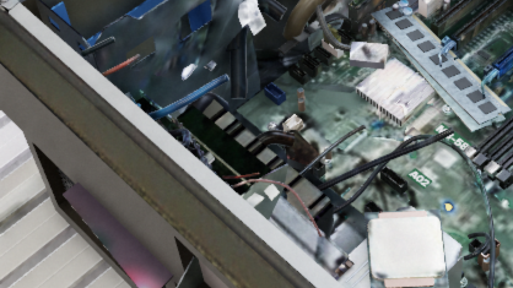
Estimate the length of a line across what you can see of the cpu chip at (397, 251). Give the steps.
Real span ≈ 4.5 cm
Endpoints: (366, 253), (444, 249)
Span in pixels = √((444 − 366)² + (253 − 249)²) = 78 px
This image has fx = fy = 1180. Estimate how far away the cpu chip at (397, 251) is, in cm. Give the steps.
Distance = focal length × real span ÷ span in pixels = 1180 × 4.5 ÷ 78 = 68.1 cm
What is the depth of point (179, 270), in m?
0.674
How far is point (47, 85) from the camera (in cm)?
70.5
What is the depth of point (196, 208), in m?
0.638
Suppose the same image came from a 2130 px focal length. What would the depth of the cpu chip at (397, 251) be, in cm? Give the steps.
Distance = focal length × real span ÷ span in pixels = 2130 × 4.5 ÷ 78 = 122.9 cm
